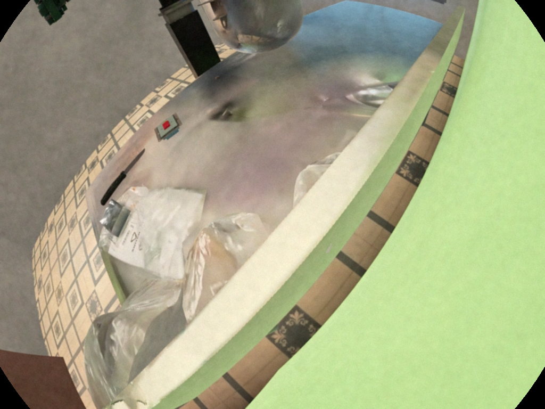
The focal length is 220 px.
In the comparison between the plastic parts bag located at (153, 241) and the black handled knife located at (104, 199), the closer to the camera is the plastic parts bag.
The z-distance from the camera to the spot at (230, 29) is 0.496m.
From the lens, the spot at (182, 210) is about 0.396m away.
Between the spot at (256, 13) and the spot at (173, 266), the greater distance from the camera belongs to the spot at (256, 13).
